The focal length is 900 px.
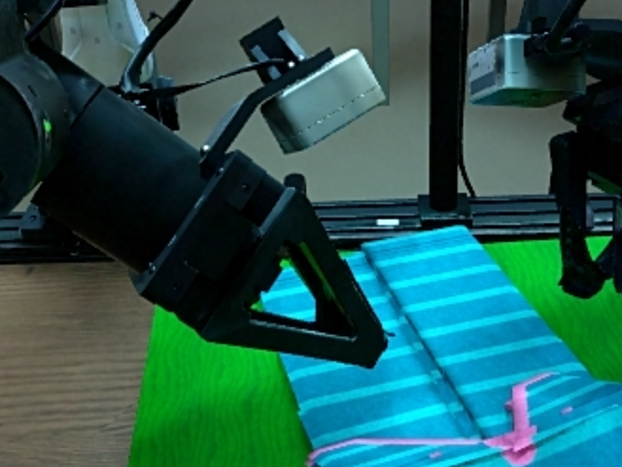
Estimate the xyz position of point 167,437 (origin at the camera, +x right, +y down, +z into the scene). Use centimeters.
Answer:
(-7.8, 11.1, 48.0)

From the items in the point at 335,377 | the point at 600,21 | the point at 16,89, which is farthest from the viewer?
the point at 335,377

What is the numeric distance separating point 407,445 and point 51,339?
1.150 ft

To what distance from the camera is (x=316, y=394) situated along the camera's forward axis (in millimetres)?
492

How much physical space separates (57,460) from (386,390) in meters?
0.227

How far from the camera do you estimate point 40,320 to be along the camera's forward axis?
69.6 centimetres

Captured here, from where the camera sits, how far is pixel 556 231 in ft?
2.419

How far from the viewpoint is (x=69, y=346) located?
66.7cm

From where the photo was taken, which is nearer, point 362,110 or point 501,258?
point 362,110

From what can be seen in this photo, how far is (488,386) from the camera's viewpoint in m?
0.492

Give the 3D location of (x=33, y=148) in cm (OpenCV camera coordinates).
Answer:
(-8.4, -2.6, 26.7)

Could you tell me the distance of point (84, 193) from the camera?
0.340 meters

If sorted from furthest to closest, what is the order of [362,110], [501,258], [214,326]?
[501,258] → [362,110] → [214,326]

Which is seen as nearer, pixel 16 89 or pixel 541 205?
pixel 16 89

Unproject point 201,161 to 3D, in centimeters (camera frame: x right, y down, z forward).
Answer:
(-4.3, -2.8, 35.4)

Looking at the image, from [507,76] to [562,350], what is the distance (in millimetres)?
186

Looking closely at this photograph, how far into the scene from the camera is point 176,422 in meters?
0.490

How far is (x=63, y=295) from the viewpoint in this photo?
0.723 meters

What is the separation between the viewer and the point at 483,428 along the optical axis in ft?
1.526

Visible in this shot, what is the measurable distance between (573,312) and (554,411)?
14.6cm

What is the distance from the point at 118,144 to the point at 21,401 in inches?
13.39

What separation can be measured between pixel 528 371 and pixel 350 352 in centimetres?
16.8

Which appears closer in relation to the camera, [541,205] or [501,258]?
[501,258]
